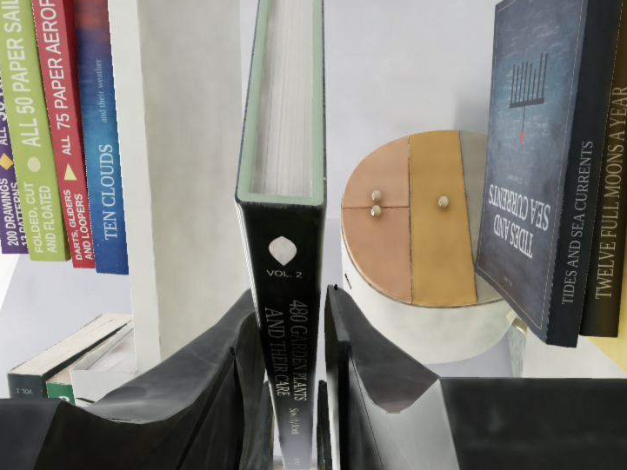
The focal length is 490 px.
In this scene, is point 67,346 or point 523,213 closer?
point 523,213

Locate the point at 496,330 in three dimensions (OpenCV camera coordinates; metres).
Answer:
(0.210, 0.110, 0.567)

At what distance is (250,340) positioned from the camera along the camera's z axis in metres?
0.117

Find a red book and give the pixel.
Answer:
[53,55]

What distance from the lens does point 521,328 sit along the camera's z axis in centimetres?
61.0

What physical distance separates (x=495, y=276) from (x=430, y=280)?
0.448 feet

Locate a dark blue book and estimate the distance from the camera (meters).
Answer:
(528, 211), 0.305 meters

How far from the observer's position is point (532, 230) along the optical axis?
0.973ft

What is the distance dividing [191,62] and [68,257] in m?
0.143

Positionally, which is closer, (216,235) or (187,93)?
(187,93)

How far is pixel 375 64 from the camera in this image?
1.990 ft

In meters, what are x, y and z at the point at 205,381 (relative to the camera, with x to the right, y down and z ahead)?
(-0.017, 0.024, 0.080)

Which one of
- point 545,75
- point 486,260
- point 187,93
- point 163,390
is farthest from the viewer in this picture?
point 486,260

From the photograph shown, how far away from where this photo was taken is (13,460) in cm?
3.3

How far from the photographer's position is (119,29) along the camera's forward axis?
0.248m

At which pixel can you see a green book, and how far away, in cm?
[30,192], 28.1 cm

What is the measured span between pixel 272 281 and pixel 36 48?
0.243m

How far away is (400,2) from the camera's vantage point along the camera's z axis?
1.707 feet

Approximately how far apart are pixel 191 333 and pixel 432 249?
0.285 metres

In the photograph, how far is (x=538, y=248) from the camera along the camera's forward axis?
28.6 centimetres
